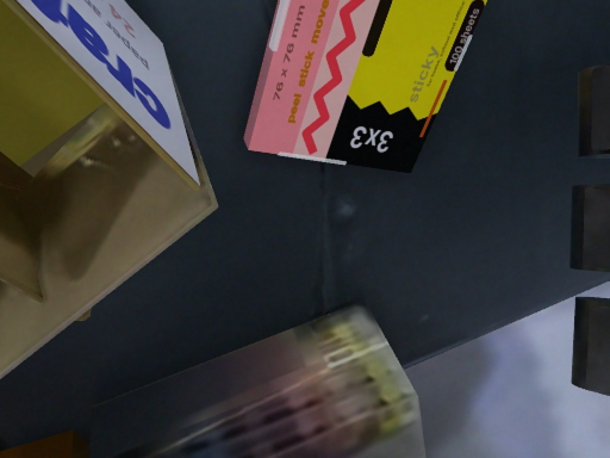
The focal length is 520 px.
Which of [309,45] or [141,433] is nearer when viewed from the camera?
[309,45]

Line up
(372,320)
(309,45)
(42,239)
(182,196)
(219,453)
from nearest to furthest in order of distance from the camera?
(182,196), (42,239), (309,45), (219,453), (372,320)

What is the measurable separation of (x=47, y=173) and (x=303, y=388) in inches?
6.10

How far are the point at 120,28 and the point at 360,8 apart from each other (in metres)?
0.09

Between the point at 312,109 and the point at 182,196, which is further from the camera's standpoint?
the point at 312,109

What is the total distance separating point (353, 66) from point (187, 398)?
184mm

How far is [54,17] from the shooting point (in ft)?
0.37

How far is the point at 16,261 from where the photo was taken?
0.15 metres

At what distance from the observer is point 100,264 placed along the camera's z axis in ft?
0.47

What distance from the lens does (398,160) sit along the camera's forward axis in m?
0.23

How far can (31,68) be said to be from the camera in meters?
0.16

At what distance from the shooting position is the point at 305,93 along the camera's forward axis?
0.666 feet

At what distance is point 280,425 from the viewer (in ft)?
0.81

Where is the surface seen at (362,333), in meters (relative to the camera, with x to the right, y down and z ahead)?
(0.031, 0.055, 0.278)

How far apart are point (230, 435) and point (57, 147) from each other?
15.1 centimetres

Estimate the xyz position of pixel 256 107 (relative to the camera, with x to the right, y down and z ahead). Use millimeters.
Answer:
(-19, -47, 204)

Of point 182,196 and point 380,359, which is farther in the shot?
point 380,359

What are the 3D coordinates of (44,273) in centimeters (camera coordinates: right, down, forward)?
(-7.7, 1.3, 15.4)

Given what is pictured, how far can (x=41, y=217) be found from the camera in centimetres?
16.9

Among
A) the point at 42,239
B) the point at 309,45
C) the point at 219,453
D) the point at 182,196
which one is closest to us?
the point at 182,196

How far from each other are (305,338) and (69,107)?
0.555 ft

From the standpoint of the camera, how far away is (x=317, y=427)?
0.24m

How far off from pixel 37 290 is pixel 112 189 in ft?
0.12
